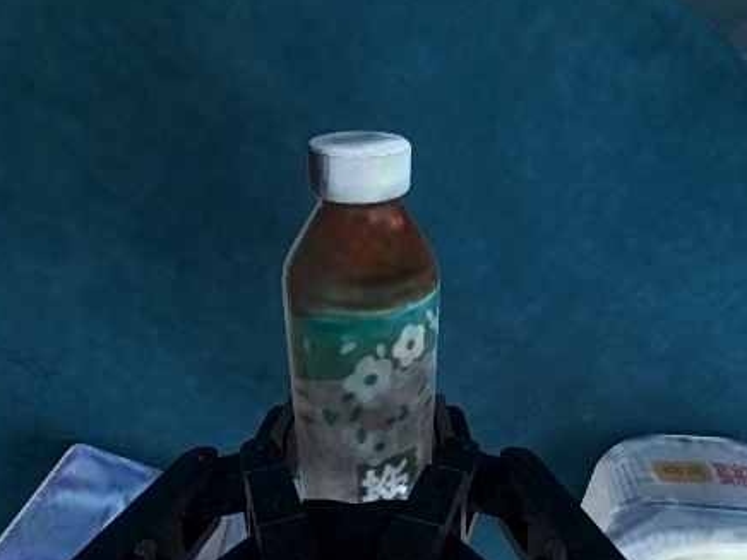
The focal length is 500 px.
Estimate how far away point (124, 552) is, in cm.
12.3
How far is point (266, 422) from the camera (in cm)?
19.5
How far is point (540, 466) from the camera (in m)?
0.158
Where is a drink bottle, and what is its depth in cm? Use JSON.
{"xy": [360, 278], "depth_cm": 14.4}
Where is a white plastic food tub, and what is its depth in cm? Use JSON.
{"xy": [682, 458], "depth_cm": 35.1}
